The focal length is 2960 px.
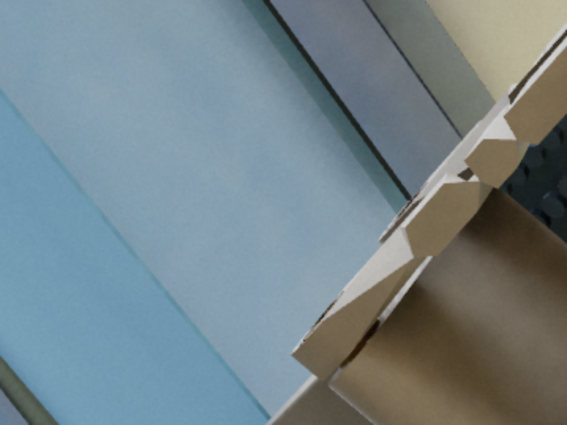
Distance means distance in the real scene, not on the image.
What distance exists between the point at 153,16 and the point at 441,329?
167mm

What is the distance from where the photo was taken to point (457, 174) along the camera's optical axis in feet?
0.943

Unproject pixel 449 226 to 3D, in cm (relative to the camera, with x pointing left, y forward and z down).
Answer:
(-1.5, 27.0, 0.1)

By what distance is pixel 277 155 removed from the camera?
44.8 centimetres

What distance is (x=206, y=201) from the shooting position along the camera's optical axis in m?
0.453

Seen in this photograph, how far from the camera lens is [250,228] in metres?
0.454

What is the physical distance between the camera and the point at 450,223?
27.0 centimetres

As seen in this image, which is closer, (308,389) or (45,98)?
(308,389)

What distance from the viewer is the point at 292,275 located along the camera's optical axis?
45.6 cm

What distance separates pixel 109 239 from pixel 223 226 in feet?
0.334

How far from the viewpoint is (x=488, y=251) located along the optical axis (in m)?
0.290

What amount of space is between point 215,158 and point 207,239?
0.014 m

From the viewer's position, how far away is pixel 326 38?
40.7 centimetres

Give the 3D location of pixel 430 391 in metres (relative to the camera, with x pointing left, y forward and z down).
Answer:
(-0.014, 0.279, 0.017)

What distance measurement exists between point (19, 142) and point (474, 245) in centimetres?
8.1

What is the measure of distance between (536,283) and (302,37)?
12.2 cm

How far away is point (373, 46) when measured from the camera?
0.408 metres

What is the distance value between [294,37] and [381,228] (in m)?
0.052

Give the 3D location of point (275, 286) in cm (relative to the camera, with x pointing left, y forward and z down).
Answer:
(0.1, 45.8, 1.1)
